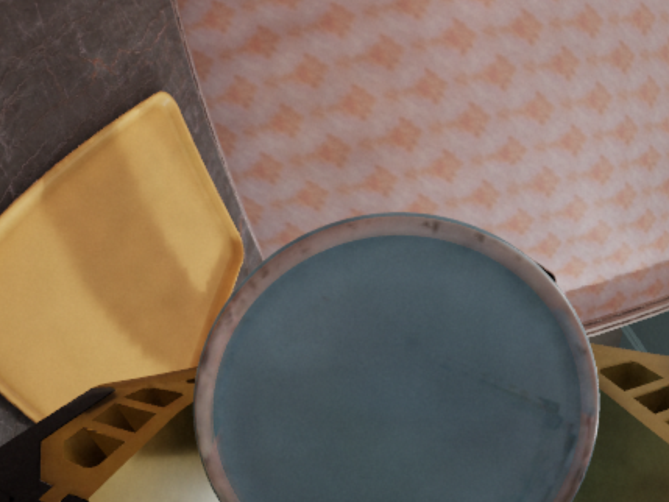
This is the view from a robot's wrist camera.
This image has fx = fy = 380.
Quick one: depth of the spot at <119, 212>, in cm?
About 33.8 centimetres.

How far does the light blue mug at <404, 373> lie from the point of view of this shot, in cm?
Depth: 4.7 centimetres.

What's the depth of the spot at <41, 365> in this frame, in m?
Somewhere near 0.219 metres.

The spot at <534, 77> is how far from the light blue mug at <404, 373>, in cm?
Around 65.0 centimetres, point to point.

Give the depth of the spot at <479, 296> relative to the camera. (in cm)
That's 4.8 centimetres.

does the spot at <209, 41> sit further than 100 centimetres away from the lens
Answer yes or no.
no

